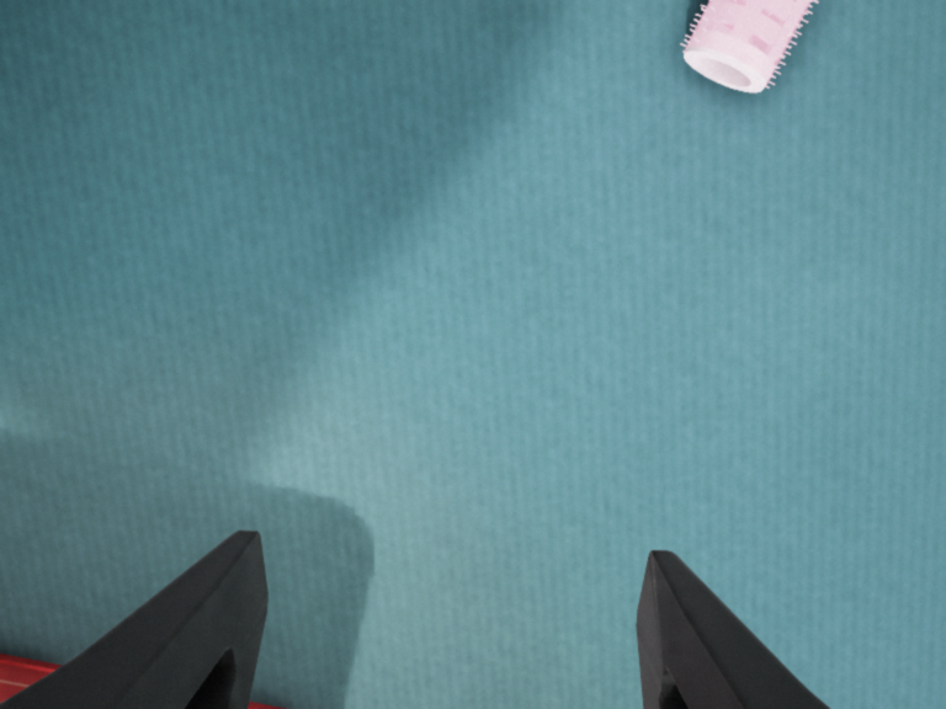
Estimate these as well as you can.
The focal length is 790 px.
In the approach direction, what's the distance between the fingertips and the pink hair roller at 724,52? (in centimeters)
10.7
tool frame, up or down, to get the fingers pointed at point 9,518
down
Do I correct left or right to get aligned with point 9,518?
left
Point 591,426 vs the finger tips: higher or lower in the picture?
Higher.
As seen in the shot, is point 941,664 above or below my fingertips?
Below.
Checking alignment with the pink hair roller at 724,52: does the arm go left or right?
right
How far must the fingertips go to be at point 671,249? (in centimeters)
12.3
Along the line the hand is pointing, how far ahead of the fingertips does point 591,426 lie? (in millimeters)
95
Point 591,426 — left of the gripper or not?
No.
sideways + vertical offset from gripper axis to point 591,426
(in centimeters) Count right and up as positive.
(3.2, -4.3)
